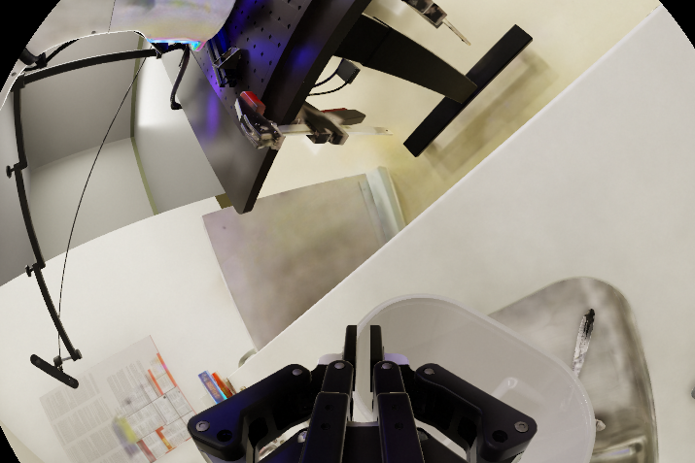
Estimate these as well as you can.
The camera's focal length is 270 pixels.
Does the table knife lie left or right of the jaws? From what I can see, right.
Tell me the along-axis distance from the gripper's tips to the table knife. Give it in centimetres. Roughly 8.0 cm.
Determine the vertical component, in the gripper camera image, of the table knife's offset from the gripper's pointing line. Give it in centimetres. Move 6.2 cm down.
